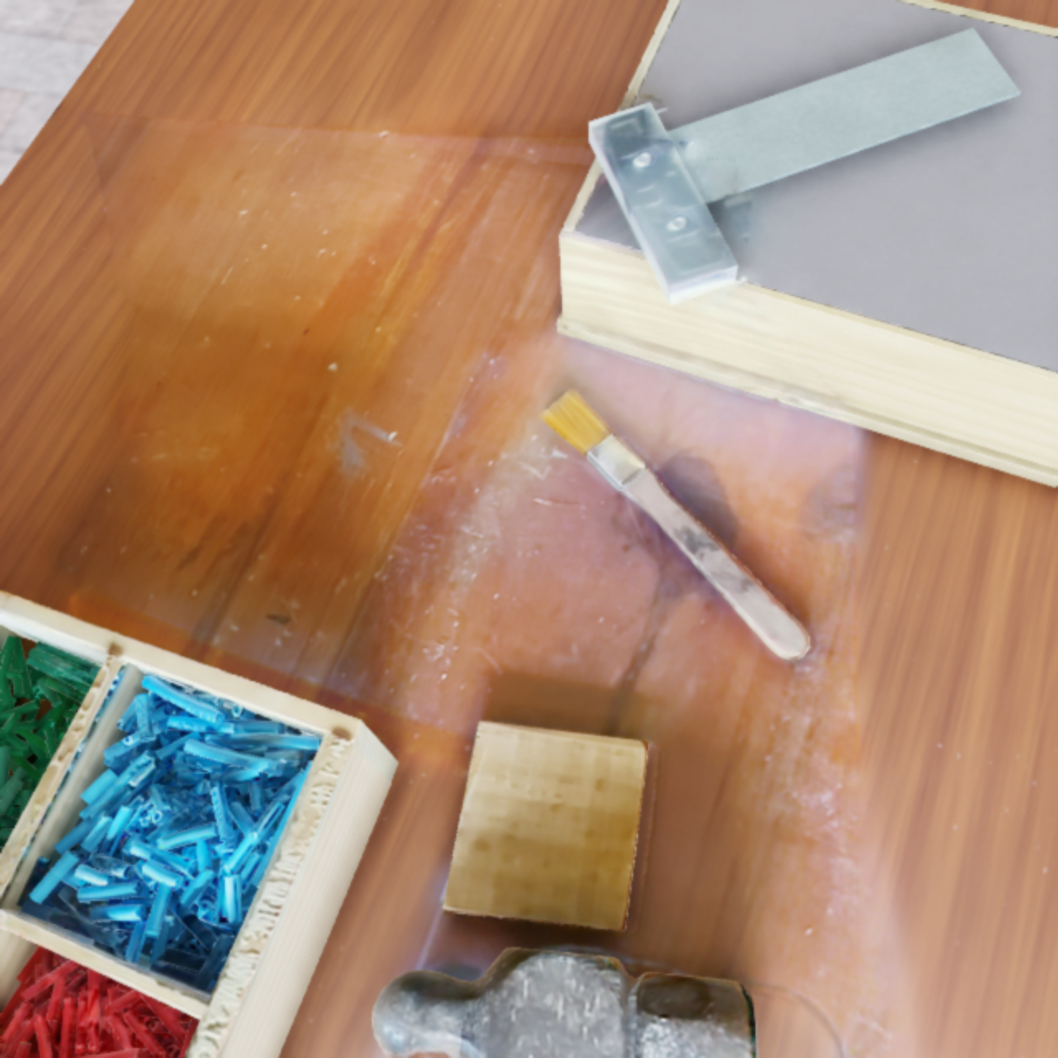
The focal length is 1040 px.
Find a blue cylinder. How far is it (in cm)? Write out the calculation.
Pixel: (271, 764)
Edge pixels: (185, 745), (283, 770)
Size in the image = √((283 - 185)² + (770 - 745)²) = 101 px
Physical size ≈ 2.9 cm
Distance from the camera = focal length · physical size / size in the image = 1040 · 2.9 / 101 = 29.9 cm
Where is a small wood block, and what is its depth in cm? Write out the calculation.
Pixel: (524, 852)
Edge pixels: (533, 921), (558, 731)
Size in the image = √((558 - 533)² + (921 - 731)²) = 192 px
Physical size ≈ 5.9 cm
Distance from the camera = focal length · physical size / size in the image = 1040 · 5.9 / 192 = 32.0 cm
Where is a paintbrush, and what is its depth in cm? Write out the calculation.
Pixel: (721, 566)
Edge pixels: (555, 401), (804, 655)
Size in the image = √((804 - 555)² + (655 - 401)²) = 356 px
Physical size ≈ 12.9 cm
Distance from the camera = focal length · physical size / size in the image = 1040 · 12.9 / 356 = 37.7 cm
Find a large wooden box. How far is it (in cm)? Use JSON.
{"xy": [744, 319], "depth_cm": 36.0}
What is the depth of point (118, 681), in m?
0.298
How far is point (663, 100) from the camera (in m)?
0.381
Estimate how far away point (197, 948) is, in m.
0.283
